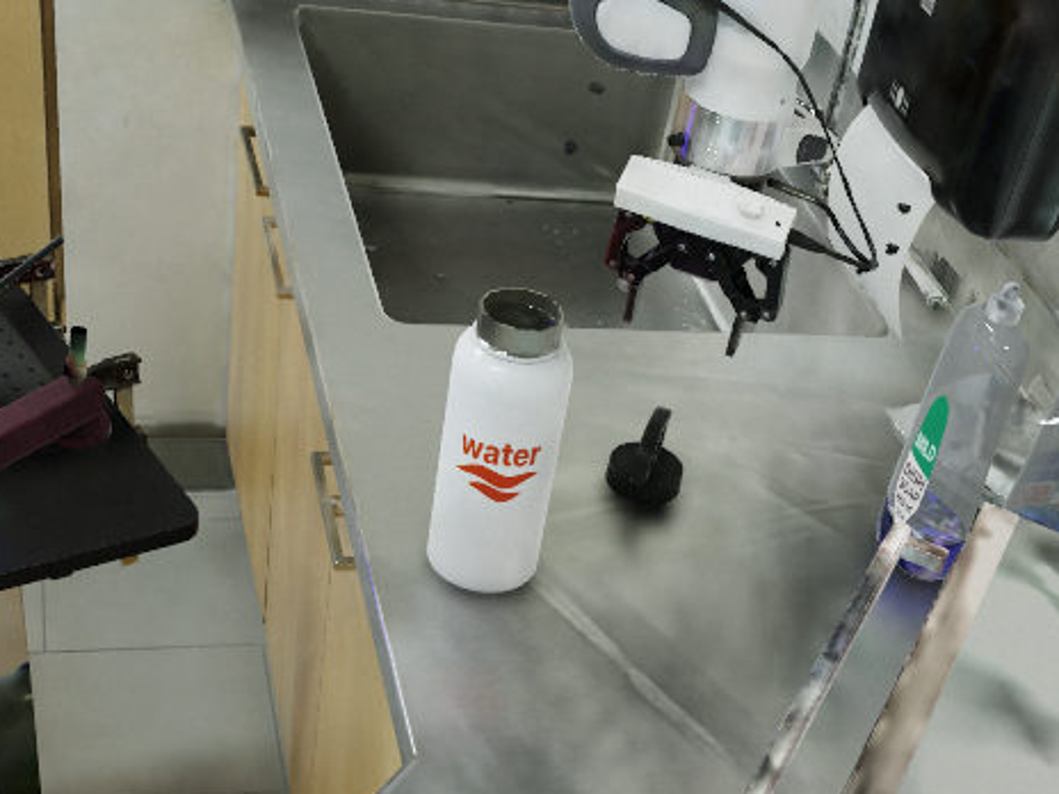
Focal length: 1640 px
need width of the white water bottle at (514, 466)
No need to be exact. Answer in a sentence.
Side to side, the width of the white water bottle at (514, 466) is about 0.1 m.
